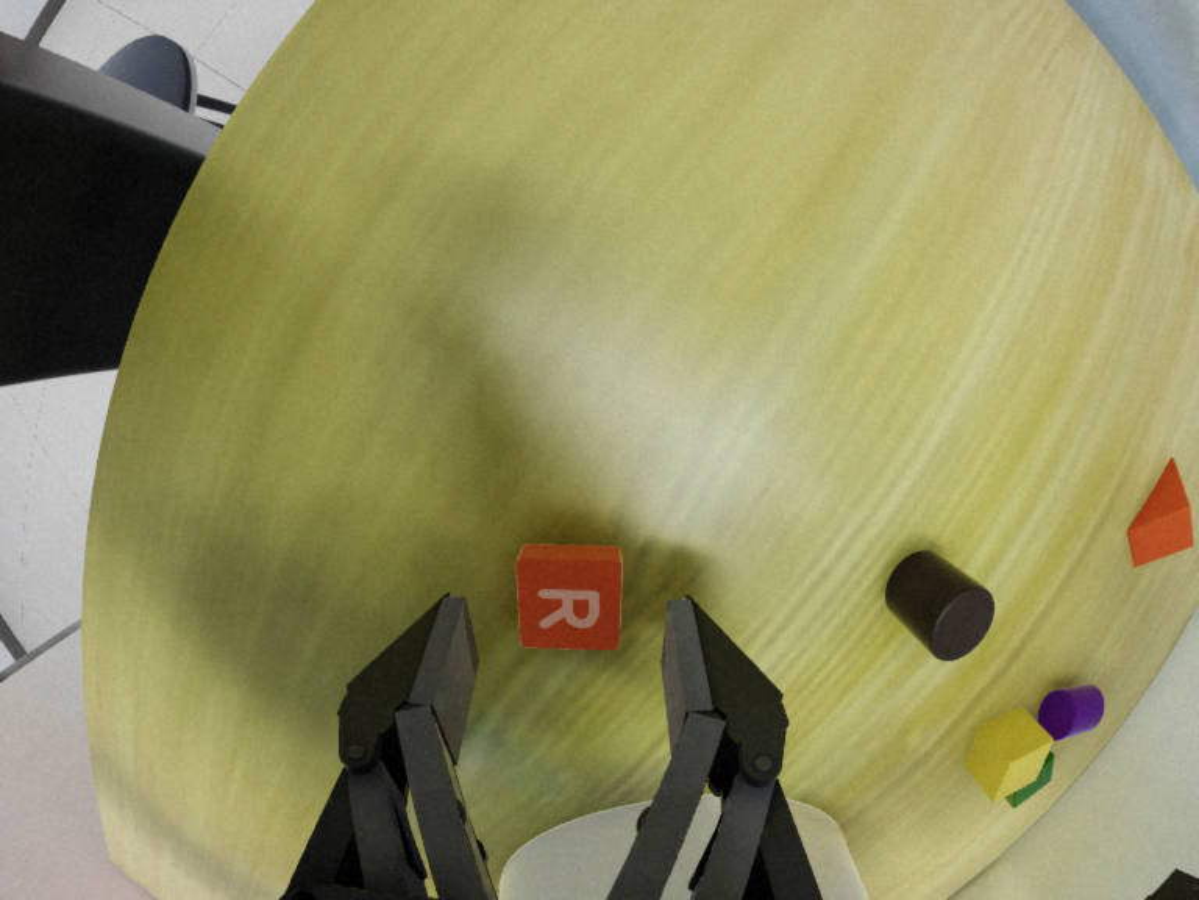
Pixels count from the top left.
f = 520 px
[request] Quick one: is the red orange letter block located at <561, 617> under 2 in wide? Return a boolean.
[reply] True
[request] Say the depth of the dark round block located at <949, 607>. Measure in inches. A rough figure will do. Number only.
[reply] 5
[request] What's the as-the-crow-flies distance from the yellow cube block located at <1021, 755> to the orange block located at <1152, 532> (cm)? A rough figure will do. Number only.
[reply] 13
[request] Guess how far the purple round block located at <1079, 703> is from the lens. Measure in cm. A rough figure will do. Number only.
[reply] 16
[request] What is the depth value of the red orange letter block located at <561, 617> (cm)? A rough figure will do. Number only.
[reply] 15
